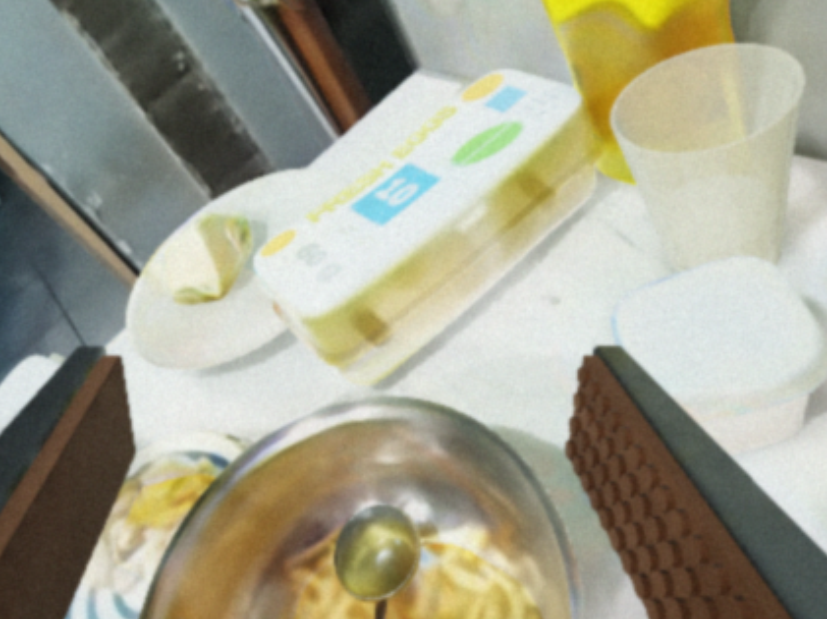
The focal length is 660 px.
Question: How far do I need to slide sideways to line up with pixel column 517, row 150?
Answer: Just about 118 mm to the right.

Question: For this image, determine the depth of the egg carton seen at column 350, row 254.
Answer: 420 mm from the camera.

Question: Exercise: find the lateral displacement from the fingertips to the metal spoon seen at column 384, row 535.
Answer: 26 mm to the right, roughly.

Question: Tell me the up/down offset of the metal spoon seen at column 384, row 535 relative to the end effector's line of sight in the wrist image.
Answer: About 221 mm down.

Question: Which way to pixel column 293, row 557 from the tool tip, left or right?
Answer: left

